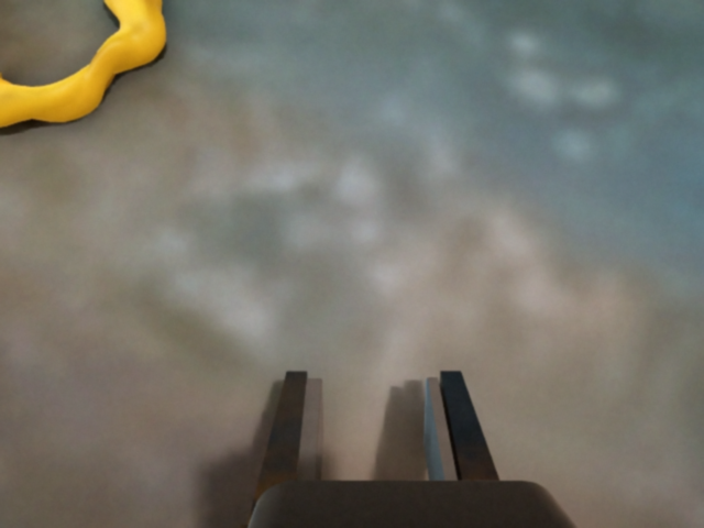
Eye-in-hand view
Euclidean the dough ring near (135, 52)–the spot at (639, 78): 0.128 m
estimated 3D distance, the spot at (345, 331) to the spot at (598, 325): 0.061 m
depth of the dough ring near (135, 52): 0.170 m
spatial distance the spot at (548, 285) to the spot at (494, 410): 0.033 m
depth to the spot at (598, 325): 0.166 m
point-to-point distance the spot at (542, 97)–the spot at (91, 257): 0.120 m
depth of the spot at (542, 97): 0.177 m
